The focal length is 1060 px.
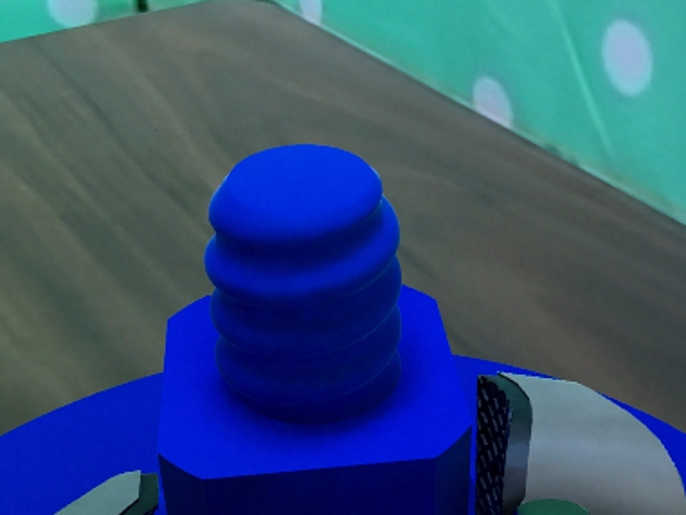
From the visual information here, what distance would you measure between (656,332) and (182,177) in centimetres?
19.9

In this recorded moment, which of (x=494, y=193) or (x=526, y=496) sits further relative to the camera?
(x=494, y=193)

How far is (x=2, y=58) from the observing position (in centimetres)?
54.5

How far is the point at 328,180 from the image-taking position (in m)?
0.113

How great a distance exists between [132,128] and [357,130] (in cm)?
9.8

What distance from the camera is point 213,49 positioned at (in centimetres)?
55.0

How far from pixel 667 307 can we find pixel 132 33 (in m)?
0.345

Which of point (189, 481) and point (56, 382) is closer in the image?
point (189, 481)

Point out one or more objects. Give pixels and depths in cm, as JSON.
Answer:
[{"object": "blue column", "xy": [377, 478], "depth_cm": 11.5}]

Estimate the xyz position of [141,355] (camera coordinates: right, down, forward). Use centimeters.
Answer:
(-6.2, 3.0, 32.9)

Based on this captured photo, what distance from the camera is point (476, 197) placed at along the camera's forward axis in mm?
409

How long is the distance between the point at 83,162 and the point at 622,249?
0.220 metres

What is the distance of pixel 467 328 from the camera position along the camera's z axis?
1.101 feet

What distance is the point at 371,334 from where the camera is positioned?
0.386 ft

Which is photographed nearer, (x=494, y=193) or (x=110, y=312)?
(x=110, y=312)

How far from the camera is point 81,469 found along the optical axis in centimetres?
21.8

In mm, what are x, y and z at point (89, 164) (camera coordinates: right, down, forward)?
(-104, -38, 441)

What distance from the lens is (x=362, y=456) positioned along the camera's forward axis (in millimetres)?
115
